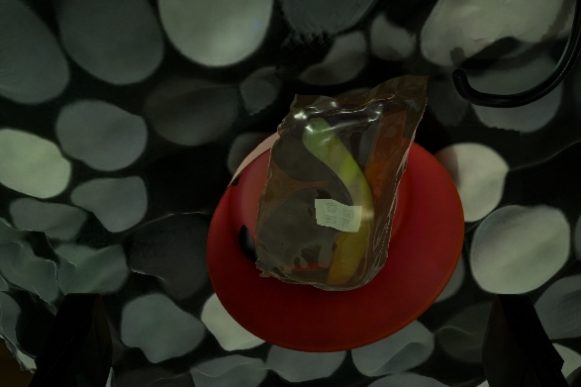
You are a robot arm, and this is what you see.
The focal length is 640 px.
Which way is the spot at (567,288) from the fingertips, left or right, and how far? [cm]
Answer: right by 15.1 centimeters
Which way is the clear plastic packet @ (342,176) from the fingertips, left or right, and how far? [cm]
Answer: right by 1.9 centimeters
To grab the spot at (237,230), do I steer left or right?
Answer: left
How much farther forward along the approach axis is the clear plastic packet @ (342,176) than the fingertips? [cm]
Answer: 9.7 centimeters
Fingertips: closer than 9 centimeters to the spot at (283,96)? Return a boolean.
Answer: false
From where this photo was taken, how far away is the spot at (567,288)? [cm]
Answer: 35.3 centimeters
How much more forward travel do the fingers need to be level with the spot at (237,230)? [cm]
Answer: 15.2 centimeters
